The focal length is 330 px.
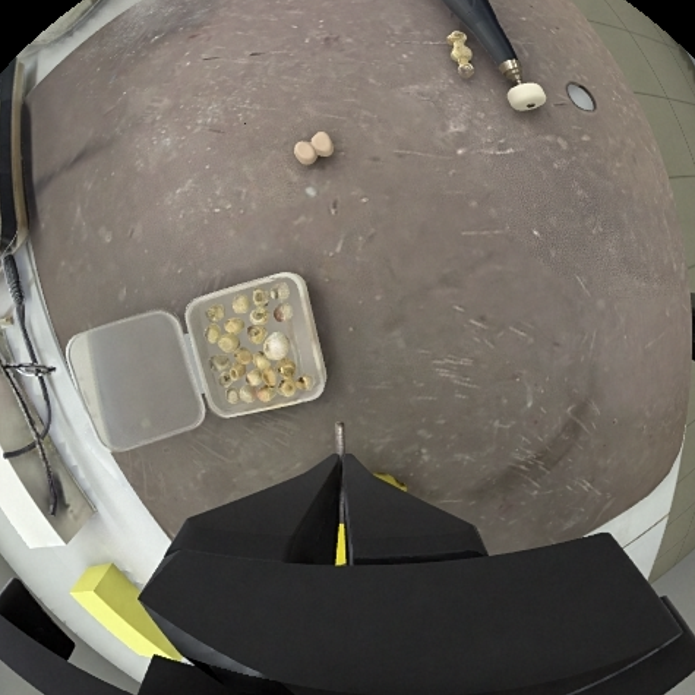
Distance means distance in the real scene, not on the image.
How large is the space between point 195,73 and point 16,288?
17.9cm

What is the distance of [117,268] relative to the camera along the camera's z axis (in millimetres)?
149

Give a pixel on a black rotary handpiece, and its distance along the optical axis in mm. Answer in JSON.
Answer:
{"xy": [501, 53], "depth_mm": 110}

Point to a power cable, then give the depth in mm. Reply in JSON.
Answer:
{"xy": [10, 258], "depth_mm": 138}

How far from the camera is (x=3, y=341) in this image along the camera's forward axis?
6.13 inches

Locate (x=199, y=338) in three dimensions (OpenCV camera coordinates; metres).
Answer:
(-0.072, -0.006, 0.149)

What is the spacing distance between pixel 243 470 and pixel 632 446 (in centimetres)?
27.2

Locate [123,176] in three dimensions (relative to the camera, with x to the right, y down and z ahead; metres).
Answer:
(-0.125, -0.101, 0.138)

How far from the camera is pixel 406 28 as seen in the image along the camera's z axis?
4.76 inches

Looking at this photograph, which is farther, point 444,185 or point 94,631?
point 94,631

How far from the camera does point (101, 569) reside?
19.1cm

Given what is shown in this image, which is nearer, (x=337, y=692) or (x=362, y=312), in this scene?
(x=337, y=692)

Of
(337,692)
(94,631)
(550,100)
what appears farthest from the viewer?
(94,631)

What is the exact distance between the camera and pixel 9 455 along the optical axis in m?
0.13

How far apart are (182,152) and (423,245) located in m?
0.13

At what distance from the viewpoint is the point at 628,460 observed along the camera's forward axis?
6.71 inches

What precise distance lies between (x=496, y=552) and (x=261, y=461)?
0.583 ft

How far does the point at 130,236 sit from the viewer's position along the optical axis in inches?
5.72

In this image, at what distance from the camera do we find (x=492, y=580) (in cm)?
3.0
